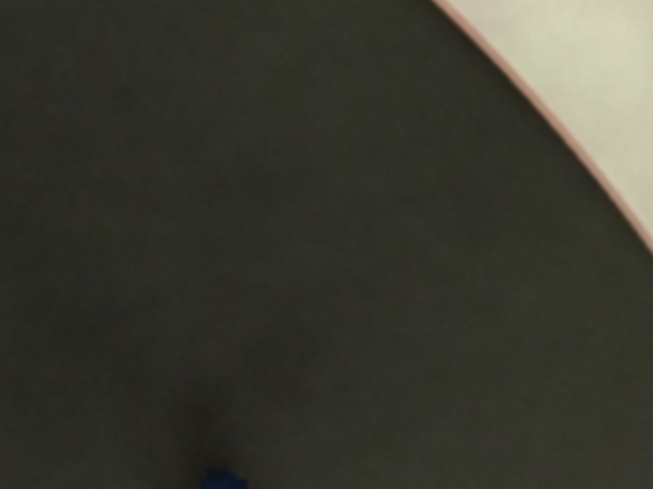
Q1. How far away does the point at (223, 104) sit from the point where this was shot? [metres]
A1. 0.133 m

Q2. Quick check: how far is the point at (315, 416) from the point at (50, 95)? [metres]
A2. 0.109 m

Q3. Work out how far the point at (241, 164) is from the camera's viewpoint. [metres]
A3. 0.136 m

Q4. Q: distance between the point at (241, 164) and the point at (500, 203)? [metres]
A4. 0.071 m

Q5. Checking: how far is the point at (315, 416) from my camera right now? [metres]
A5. 0.152 m

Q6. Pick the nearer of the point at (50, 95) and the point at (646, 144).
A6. the point at (50, 95)

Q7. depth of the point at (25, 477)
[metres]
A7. 0.141 m

